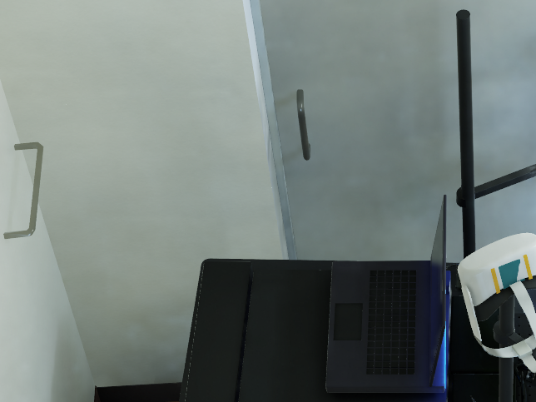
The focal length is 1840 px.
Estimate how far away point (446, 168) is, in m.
4.864
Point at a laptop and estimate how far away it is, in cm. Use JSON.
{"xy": [402, 297], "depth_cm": 438.4}
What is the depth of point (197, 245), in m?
4.862
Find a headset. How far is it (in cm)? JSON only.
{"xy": [495, 277], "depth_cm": 364.1}
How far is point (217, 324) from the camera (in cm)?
446.9
